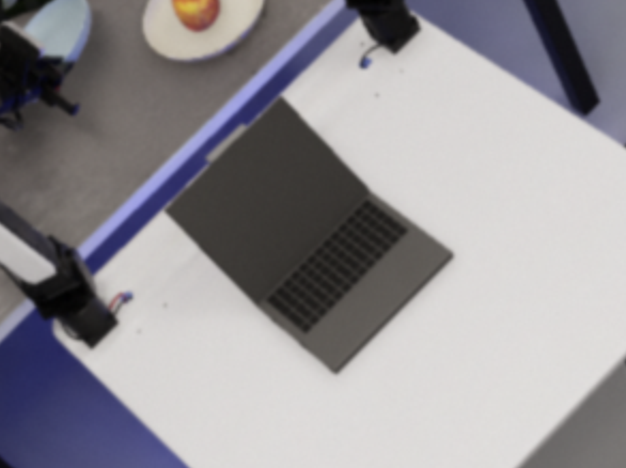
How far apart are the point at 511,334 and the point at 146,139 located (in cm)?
70.4

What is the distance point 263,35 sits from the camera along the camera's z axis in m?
2.838

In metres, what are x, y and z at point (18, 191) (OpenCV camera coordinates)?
(-0.437, -0.063, 2.857)

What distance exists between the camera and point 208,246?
8.326ft

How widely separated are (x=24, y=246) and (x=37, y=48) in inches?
12.51

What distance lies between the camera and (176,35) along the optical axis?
2.902m

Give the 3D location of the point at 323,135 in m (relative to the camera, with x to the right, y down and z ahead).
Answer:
(0.015, -0.137, 2.691)

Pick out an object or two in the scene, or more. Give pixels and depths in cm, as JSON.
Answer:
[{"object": "laptop", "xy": [278, 229], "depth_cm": 255.6}, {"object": "red apple", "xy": [197, 16], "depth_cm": 284.1}]

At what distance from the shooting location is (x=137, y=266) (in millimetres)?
2693

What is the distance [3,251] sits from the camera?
7.983 ft

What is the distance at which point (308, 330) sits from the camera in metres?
2.493

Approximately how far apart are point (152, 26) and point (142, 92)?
0.113 meters

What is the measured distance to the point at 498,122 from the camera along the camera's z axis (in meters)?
2.580

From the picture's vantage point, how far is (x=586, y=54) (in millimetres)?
3567
